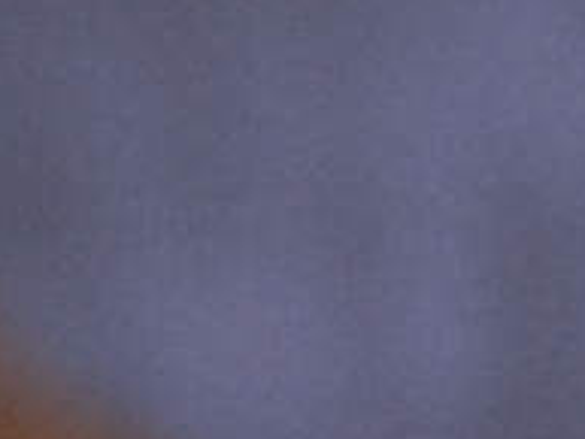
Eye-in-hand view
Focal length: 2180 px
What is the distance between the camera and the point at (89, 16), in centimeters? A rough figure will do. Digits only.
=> 10
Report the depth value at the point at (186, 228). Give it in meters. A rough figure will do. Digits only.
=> 0.10
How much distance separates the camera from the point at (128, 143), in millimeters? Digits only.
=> 99
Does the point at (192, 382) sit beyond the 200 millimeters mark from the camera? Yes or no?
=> no
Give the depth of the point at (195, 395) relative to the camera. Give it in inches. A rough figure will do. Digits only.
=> 4
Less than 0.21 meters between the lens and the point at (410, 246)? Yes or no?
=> yes
